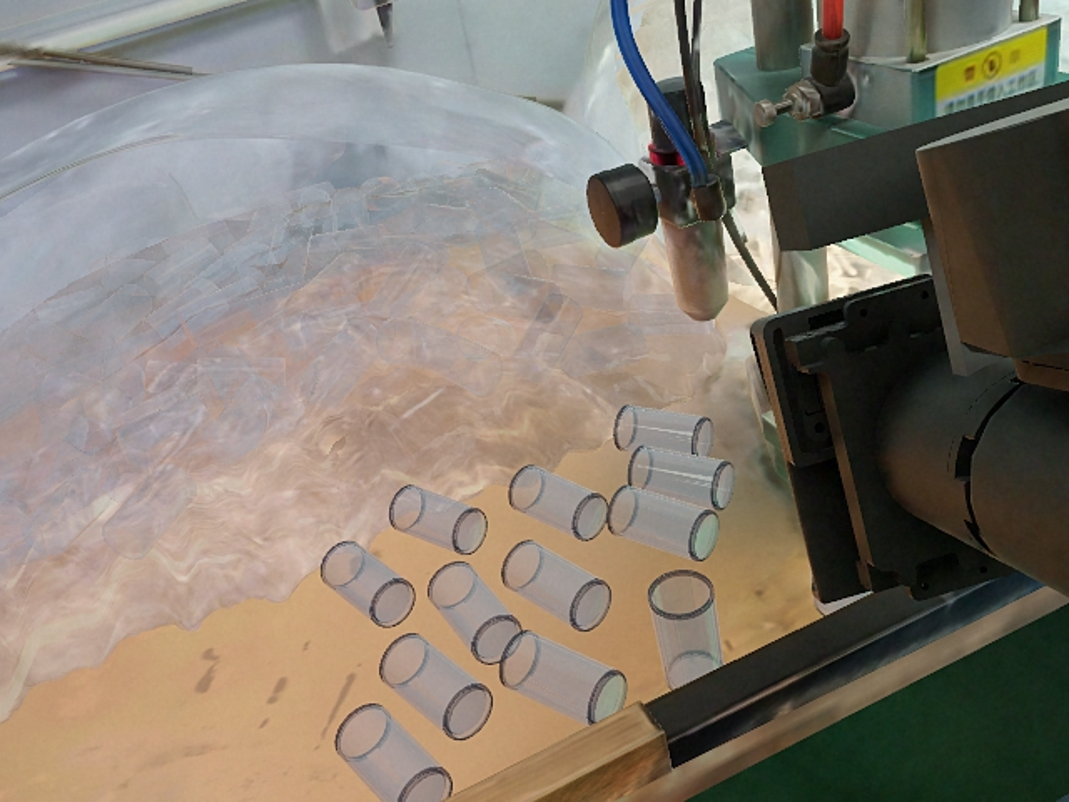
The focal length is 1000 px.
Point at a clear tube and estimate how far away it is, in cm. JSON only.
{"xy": [637, 508], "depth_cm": 55.0}
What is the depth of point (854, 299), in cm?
31.2
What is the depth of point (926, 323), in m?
0.31
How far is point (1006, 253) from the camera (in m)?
0.21
